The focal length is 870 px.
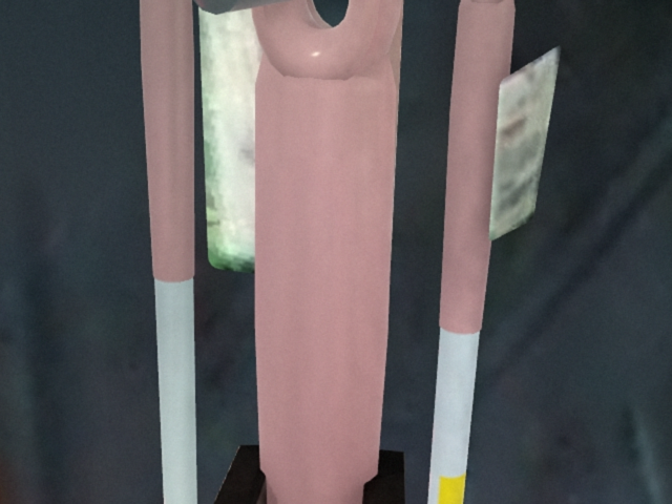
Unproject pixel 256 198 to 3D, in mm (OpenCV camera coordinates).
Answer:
(-12, -8, 129)

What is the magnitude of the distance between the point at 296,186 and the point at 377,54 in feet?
0.070

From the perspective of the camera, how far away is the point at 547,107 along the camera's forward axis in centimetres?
31.9

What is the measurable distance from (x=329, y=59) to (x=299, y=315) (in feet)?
0.124

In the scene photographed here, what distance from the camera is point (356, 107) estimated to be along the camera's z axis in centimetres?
11.8

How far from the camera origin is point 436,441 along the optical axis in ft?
1.242

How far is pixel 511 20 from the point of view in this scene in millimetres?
317

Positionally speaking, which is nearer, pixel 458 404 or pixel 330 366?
pixel 330 366

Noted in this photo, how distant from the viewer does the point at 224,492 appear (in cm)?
13.9

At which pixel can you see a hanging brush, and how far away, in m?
(176, 436), 0.391 m

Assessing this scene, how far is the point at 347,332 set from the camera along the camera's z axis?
0.130 m

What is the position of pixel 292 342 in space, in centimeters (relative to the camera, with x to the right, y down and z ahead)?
(-0.7, 1.4, 13.1)

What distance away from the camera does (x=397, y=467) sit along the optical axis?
0.148 metres

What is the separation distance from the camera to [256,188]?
0.422ft

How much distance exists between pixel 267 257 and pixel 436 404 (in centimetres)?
25.9

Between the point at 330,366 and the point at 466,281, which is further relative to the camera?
the point at 466,281

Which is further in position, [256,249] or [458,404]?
[458,404]
